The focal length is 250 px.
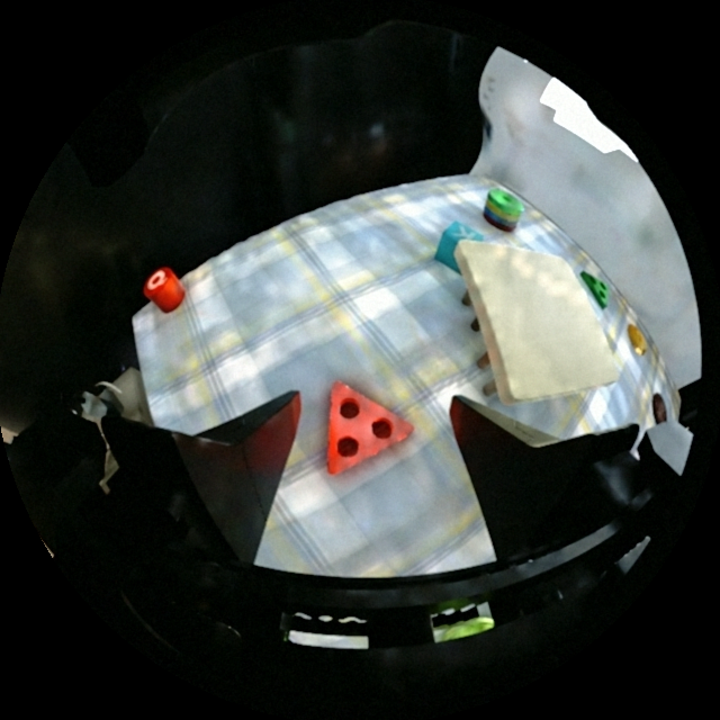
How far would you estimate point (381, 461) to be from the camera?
0.135 m

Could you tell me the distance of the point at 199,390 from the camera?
0.486 feet

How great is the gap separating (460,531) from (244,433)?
0.133 meters

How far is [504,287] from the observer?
128mm

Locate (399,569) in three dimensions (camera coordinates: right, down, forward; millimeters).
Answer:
(23, 120, 108)

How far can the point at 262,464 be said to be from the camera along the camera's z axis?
0.228ft

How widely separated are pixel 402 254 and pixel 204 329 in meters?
0.173

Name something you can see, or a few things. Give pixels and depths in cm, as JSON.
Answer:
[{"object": "red triangle", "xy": [362, 433], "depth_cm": 13.4}, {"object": "green triangle", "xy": [600, 286], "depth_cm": 19.9}, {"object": "red cylinder", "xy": [160, 287], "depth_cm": 15.1}, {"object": "cream square slab", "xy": [524, 308], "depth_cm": 12.3}]

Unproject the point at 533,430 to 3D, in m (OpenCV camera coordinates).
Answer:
(0.056, 0.023, 0.066)

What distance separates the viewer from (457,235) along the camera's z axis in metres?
0.173

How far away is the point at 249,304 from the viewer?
0.176 meters

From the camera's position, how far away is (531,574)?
0.072 feet

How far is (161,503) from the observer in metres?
0.034

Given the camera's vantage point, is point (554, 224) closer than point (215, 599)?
No

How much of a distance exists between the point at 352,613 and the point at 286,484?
11.8cm

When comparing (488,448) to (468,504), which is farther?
(468,504)

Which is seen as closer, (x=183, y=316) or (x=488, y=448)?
(x=488, y=448)

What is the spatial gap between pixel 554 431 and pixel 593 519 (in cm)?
14.2
